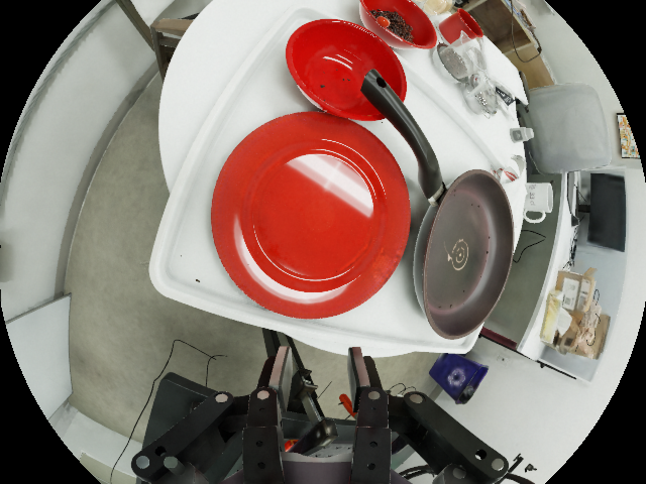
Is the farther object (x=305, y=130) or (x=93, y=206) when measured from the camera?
(x=93, y=206)

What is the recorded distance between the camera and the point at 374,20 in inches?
8.43

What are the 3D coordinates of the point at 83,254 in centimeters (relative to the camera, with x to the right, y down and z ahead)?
(-116.8, 6.1, 65.4)

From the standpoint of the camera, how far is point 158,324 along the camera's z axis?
83.5 centimetres

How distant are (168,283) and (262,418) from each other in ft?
0.694

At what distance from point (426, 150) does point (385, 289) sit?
0.686ft

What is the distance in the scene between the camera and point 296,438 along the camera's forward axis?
23.3 cm

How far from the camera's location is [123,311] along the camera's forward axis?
2.499 ft

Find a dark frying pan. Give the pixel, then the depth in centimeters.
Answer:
(445,256), 36.6 centimeters

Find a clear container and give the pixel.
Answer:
(457, 58)

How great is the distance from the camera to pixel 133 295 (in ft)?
2.556

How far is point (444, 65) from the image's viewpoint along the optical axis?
0.301 m

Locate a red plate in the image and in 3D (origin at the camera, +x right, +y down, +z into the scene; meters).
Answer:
(322, 235), at (-0.001, -0.008, 0.283)

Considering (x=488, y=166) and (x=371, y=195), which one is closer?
(x=371, y=195)

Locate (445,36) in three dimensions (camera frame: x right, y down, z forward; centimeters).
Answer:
(28.8, -48.3, 31.7)

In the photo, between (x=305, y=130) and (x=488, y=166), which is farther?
(x=488, y=166)

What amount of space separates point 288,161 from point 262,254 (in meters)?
0.115

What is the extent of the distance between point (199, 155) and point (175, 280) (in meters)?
0.147

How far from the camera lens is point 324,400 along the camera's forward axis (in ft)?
3.945

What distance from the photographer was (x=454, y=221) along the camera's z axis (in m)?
0.364
